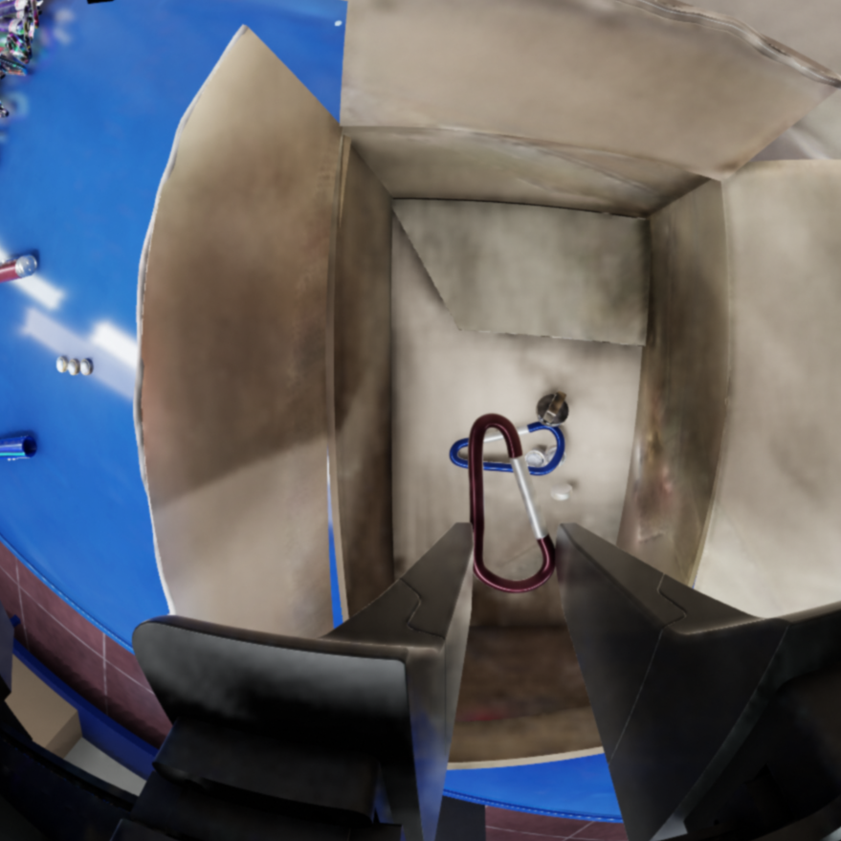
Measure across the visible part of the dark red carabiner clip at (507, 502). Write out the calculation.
True span ≈ 1.6 cm
Opposite edges: (469, 505), (538, 501)
Span in the image = sqrt((538 - 469)^2 + (505 - 501)^2) = 69 px
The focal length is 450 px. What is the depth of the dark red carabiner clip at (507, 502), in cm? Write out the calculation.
Distance from the camera = focal length * true span / span in the image = 450 * 1.6 / 69 = 10.4 cm
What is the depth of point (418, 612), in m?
0.061
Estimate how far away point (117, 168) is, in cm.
15.4
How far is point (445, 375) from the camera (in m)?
0.174
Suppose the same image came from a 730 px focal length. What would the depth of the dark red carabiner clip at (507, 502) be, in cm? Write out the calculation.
Distance from the camera = focal length * true span / span in the image = 730 * 1.6 / 69 = 16.9 cm
